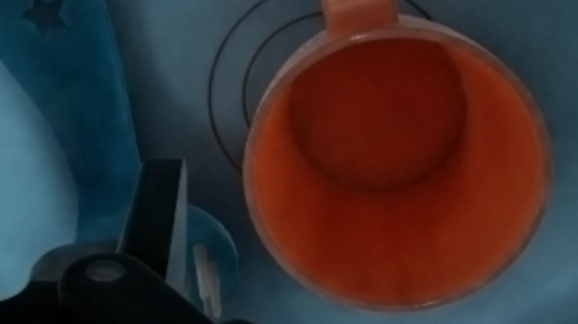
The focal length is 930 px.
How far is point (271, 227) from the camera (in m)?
0.185
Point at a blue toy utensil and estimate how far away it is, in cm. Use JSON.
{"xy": [98, 111], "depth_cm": 21.2}
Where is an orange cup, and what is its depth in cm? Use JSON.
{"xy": [373, 187], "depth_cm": 21.9}
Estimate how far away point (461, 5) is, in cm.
20.7
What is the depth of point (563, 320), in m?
0.230
